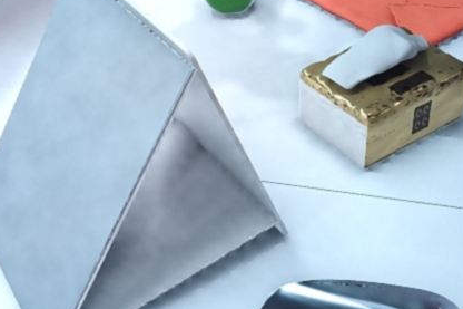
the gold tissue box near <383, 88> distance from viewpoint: 660 mm
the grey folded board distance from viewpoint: 541 mm
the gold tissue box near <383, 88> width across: 147 mm
